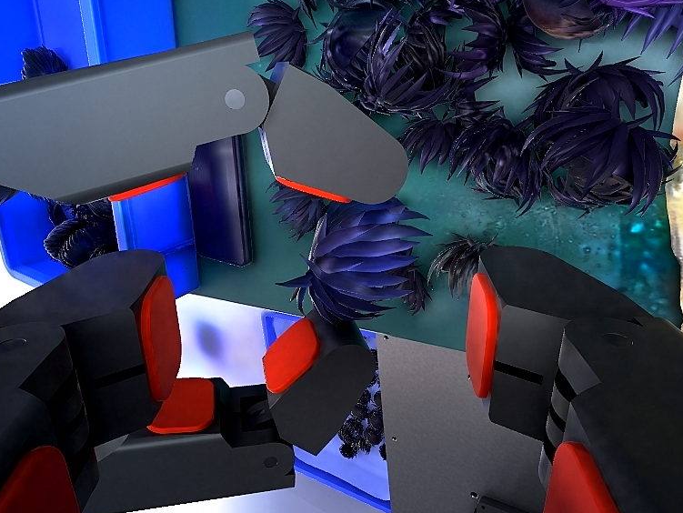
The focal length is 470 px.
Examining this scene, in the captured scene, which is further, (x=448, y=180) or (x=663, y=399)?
(x=448, y=180)

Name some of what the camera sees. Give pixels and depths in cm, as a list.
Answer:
- toy wig (356, 230): 17.4 cm

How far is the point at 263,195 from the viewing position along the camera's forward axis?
446mm

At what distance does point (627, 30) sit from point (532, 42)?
0.045 metres

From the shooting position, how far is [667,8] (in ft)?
0.742

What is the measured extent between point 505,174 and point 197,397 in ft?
0.660

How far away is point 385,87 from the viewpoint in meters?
0.273

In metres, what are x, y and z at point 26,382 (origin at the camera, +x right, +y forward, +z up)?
(-0.061, 0.091, -0.024)

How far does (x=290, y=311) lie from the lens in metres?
0.473

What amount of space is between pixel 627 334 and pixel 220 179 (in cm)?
40.4

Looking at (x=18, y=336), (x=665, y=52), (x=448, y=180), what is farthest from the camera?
(x=448, y=180)

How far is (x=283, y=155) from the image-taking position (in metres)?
0.158

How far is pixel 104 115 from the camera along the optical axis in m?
0.140

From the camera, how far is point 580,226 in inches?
11.71

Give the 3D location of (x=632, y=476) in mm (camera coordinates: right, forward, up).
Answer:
(42, 68, -32)

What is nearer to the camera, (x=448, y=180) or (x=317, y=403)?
(x=317, y=403)

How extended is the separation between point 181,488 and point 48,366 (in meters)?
0.122

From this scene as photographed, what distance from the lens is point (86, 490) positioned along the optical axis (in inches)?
4.47
